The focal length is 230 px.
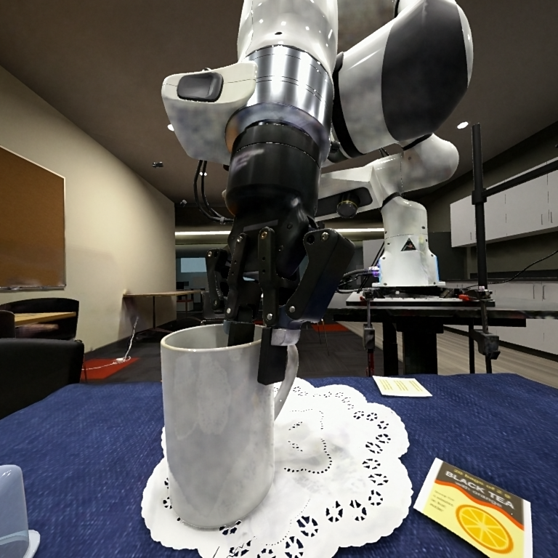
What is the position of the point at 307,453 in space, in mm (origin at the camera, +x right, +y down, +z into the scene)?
(27, 164, 215)

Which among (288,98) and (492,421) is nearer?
(288,98)

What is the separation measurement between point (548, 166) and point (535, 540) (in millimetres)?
847

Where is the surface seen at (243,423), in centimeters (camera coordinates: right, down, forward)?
(-2.5, 9.9, 15.7)

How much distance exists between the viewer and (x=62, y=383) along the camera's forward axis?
0.523m

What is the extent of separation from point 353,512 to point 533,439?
21.5cm

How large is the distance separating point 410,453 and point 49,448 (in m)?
0.366

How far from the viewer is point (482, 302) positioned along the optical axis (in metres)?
0.435

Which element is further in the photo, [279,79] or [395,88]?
[395,88]

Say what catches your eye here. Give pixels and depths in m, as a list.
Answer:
- mug [221,442]: 0.151 m
- white doily [352,479]: 0.181 m
- cream square packet [413,386]: 0.340 m
- printed tea packet [457,508]: 0.159 m

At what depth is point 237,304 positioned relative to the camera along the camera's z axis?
178 millimetres

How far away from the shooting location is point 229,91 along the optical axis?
15.9 centimetres

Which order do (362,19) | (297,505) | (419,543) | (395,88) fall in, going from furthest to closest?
(362,19) → (395,88) → (297,505) → (419,543)

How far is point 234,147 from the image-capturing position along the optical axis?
0.172 meters

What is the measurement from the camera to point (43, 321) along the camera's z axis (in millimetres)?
1318

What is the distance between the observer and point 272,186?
0.151 meters

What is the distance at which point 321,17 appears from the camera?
172 mm

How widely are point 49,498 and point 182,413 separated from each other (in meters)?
0.151
